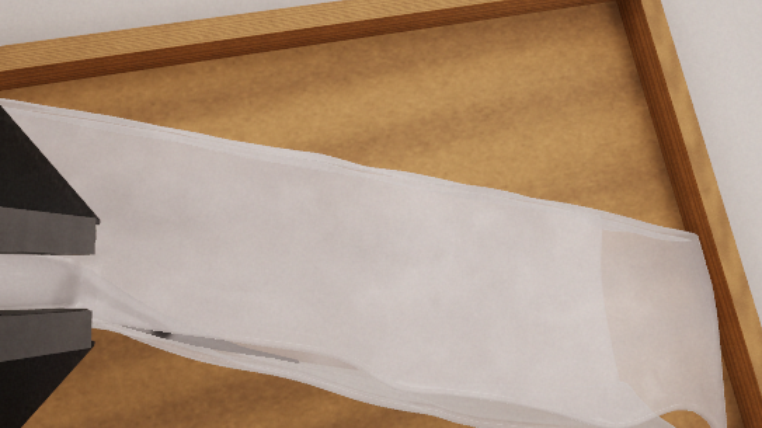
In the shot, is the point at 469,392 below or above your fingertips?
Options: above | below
below

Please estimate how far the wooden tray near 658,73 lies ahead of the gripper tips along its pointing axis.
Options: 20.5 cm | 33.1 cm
20.5 cm

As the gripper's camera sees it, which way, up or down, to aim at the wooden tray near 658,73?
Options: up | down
up

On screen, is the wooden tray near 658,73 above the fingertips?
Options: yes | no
yes

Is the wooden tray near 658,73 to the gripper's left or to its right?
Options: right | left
right

